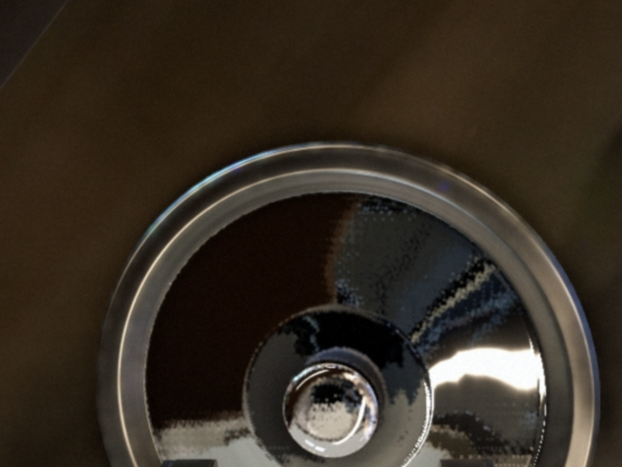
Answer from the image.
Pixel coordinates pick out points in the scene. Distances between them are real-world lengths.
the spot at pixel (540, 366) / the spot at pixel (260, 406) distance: 0.054m.
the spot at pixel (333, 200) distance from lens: 0.189m.
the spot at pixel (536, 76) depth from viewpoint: 0.180m.
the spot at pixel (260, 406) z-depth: 0.193m.
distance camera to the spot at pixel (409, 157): 0.182m.
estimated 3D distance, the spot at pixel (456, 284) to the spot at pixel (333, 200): 0.028m.
